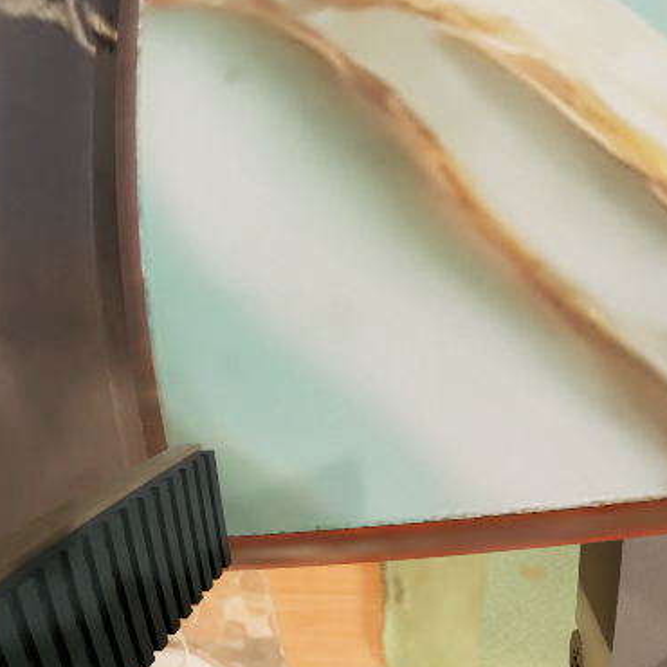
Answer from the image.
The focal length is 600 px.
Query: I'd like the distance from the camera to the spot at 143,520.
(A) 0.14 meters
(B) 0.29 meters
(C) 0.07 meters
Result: C
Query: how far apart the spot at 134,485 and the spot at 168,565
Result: 0.01 meters
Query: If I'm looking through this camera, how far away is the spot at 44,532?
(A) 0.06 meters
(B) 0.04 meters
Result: A
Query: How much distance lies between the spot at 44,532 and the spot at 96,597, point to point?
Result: 0.01 meters
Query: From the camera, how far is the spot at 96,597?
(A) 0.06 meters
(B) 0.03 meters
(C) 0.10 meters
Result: A
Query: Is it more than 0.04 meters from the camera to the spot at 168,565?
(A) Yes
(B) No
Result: A
